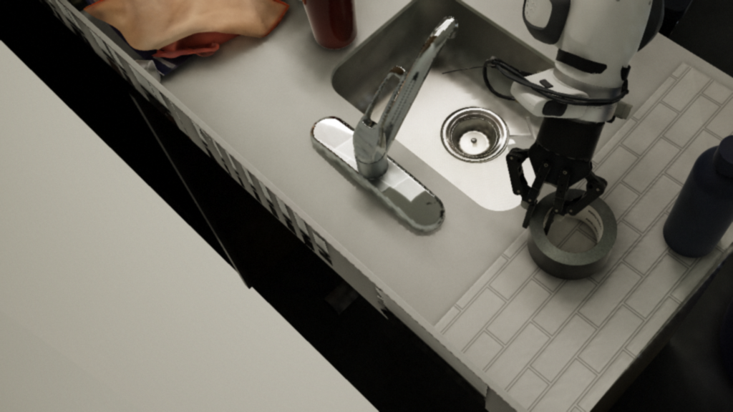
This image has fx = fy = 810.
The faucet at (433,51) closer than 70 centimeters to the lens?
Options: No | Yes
No
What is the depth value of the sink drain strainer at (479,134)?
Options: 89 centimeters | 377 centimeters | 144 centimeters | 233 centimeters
144 centimeters
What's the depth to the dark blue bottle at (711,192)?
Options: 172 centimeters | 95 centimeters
95 centimeters
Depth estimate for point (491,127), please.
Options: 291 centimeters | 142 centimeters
142 centimeters
